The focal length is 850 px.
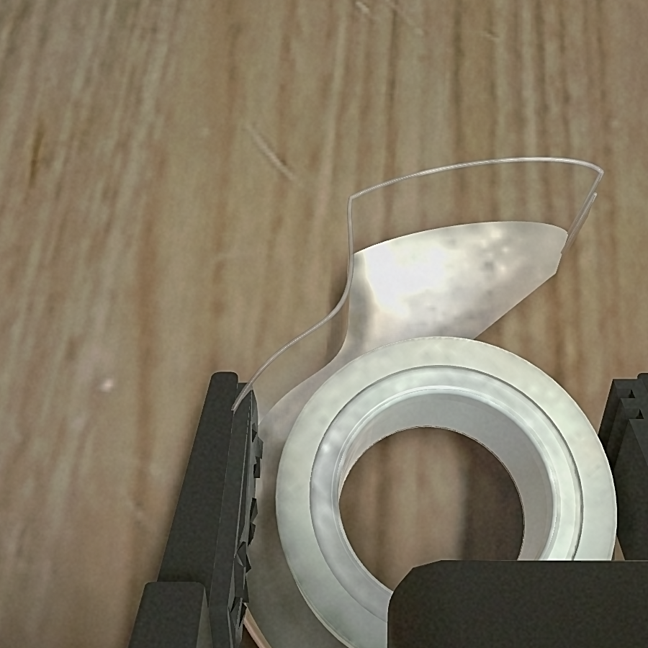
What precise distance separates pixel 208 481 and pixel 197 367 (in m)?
0.053

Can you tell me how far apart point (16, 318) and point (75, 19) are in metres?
0.070

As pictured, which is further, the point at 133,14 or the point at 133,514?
the point at 133,14

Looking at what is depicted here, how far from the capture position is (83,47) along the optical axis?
0.181m

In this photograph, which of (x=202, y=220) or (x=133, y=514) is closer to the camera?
(x=133, y=514)

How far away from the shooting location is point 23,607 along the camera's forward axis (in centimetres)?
13.8

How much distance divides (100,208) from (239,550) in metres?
0.090

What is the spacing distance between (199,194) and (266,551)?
2.93 inches

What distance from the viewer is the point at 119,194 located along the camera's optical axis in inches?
6.59

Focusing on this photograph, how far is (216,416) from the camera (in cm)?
11.2

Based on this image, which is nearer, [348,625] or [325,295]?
[348,625]

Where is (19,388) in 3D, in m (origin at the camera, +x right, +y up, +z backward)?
(-0.055, -0.012, -0.152)

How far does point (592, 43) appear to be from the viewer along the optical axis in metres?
0.182

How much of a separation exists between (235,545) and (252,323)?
2.55 inches

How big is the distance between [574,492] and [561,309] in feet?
0.182

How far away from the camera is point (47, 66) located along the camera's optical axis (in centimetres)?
17.9

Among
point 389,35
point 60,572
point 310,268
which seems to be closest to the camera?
point 60,572

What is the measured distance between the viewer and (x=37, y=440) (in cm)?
14.9

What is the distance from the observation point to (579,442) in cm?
11.3

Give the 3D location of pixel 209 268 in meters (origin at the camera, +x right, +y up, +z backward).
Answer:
(-0.022, 0.011, -0.161)

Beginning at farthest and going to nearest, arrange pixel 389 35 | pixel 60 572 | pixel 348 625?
pixel 389 35 → pixel 60 572 → pixel 348 625

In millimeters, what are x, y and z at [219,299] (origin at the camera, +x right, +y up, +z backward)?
(-20, 5, -159)

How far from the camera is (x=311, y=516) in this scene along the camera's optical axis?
0.361 feet
